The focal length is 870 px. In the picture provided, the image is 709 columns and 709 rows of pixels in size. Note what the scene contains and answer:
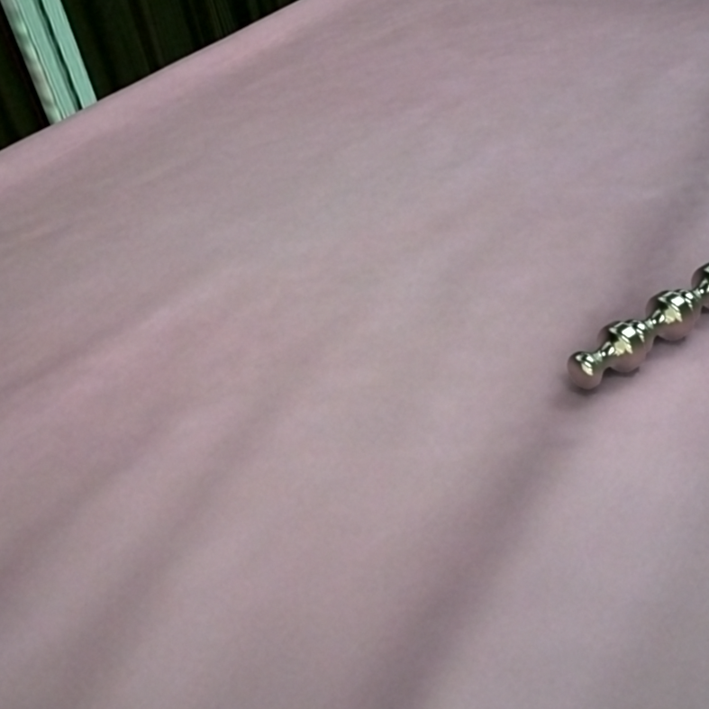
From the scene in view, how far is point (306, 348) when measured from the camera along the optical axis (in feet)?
0.76

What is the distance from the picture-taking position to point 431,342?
8.72 inches

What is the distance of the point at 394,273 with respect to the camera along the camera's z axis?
255 millimetres

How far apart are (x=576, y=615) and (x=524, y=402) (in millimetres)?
58

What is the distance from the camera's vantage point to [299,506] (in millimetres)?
183

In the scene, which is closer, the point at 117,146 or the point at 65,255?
the point at 65,255

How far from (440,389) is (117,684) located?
93mm

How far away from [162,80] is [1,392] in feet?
0.91

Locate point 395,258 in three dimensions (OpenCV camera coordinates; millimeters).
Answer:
(12, -29, 262)

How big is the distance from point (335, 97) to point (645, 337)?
0.828 ft

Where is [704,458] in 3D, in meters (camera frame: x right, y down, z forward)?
(0.069, 0.020, 0.169)

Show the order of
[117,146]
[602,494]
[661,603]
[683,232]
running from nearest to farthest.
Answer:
[661,603] → [602,494] → [683,232] → [117,146]

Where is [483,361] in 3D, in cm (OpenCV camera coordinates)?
(3.1, 0.2, 21.0)

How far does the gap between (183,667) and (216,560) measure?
24mm

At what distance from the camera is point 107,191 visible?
1.189 ft

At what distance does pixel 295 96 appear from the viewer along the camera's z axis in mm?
416

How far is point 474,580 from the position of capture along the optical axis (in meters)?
0.16

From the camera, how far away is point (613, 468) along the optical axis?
17.2cm

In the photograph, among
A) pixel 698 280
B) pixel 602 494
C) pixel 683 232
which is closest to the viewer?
pixel 602 494

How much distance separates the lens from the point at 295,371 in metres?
0.22

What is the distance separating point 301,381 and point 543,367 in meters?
0.06

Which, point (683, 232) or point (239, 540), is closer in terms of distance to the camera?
point (239, 540)

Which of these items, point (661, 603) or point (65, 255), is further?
point (65, 255)
